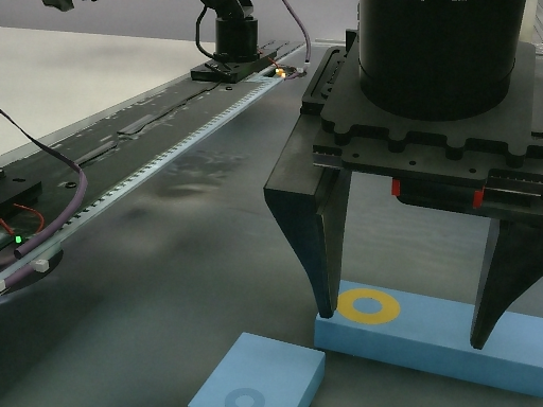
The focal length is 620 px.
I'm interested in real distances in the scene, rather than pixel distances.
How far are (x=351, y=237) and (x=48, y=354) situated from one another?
21.0 centimetres

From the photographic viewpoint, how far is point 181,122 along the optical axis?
2.219ft

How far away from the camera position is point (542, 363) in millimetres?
276

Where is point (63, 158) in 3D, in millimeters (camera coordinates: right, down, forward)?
(-157, -34, 467)

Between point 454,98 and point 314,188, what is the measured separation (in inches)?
2.36

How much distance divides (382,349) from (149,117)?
0.447 metres

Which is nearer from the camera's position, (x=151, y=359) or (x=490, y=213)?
(x=490, y=213)

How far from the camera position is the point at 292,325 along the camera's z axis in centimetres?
33.0

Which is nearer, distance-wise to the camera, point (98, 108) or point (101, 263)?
point (101, 263)

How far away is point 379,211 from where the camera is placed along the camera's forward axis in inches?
18.40

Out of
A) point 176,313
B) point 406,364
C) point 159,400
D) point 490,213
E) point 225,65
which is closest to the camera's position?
point 490,213

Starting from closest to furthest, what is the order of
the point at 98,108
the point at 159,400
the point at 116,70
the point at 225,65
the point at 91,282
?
the point at 159,400 → the point at 91,282 → the point at 98,108 → the point at 225,65 → the point at 116,70

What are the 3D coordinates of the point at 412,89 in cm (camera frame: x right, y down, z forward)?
(4.9, -4.0, 21.6)

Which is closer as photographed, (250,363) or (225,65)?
(250,363)

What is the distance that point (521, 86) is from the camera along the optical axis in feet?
0.763

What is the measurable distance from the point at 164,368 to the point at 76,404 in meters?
0.043

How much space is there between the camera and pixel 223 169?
0.547m

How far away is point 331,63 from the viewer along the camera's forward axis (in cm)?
29.5

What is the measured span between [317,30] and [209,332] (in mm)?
970

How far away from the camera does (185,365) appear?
299mm

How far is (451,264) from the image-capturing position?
15.50 inches

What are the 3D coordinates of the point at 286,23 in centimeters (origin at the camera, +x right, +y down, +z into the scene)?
(3.0, -35.1, 121.2)

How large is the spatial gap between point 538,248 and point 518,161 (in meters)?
0.033
